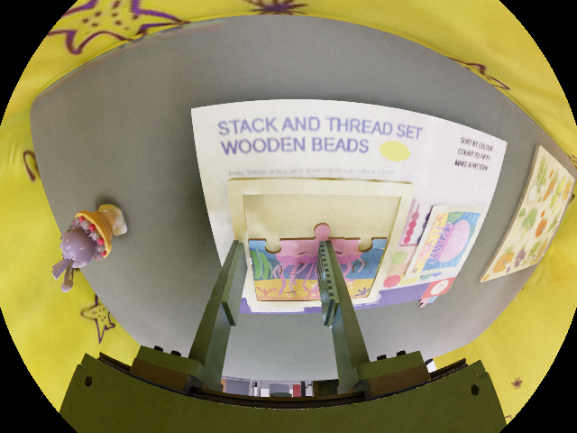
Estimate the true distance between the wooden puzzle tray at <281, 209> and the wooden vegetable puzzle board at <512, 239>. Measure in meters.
0.342 meters.
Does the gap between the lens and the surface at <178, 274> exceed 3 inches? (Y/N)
Y.
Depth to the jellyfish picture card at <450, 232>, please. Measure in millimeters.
128 millimeters.
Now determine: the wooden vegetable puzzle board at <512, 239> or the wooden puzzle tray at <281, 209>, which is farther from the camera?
The wooden vegetable puzzle board.
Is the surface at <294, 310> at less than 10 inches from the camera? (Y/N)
Y.
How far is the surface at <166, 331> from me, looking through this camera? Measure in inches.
10.9 inches.
